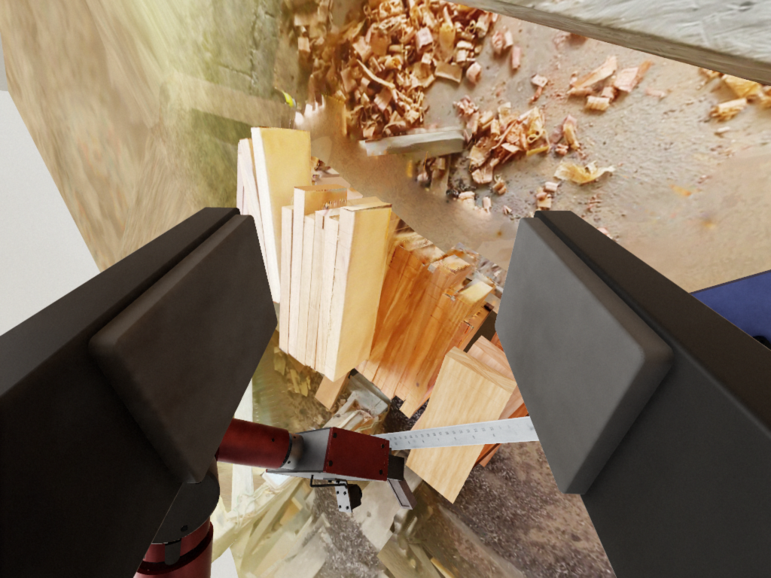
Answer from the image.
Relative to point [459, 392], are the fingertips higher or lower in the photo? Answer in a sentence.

The fingertips are higher in the photo.

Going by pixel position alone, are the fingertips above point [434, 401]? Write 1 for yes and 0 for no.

1.

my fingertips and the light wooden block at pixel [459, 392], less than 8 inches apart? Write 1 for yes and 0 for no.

0

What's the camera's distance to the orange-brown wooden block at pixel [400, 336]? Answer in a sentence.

The orange-brown wooden block at pixel [400, 336] sits 18.5 inches from the camera.

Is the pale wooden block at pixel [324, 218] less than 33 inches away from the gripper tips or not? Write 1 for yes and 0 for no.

1

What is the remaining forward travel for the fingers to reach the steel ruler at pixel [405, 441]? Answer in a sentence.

Depth-wise, along the approach, the steel ruler at pixel [405, 441] lies in front of the fingers by 7.5 inches.

